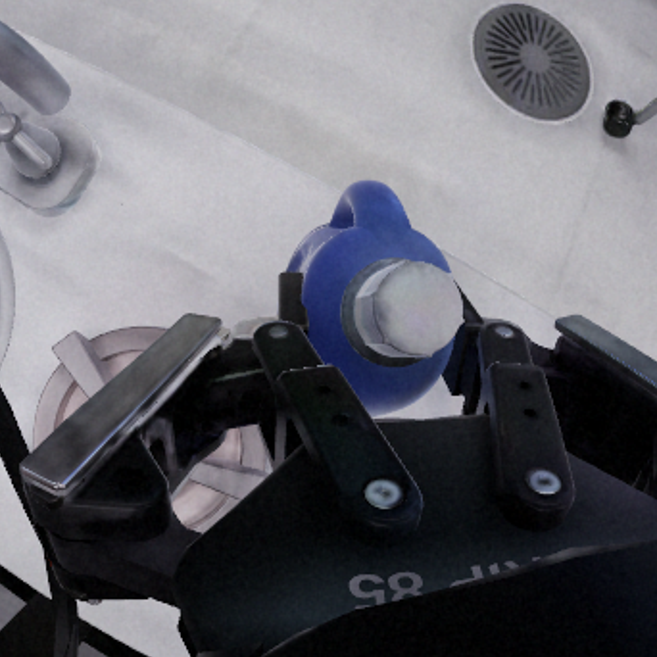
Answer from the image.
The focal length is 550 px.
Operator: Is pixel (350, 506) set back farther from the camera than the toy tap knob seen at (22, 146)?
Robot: No
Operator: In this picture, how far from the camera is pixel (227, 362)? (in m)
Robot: 0.121
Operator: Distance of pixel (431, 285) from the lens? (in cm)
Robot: 11.1
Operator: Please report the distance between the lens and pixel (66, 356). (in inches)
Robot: 10.3
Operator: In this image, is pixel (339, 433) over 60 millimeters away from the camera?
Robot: Yes
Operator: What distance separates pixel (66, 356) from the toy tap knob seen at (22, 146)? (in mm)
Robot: 110
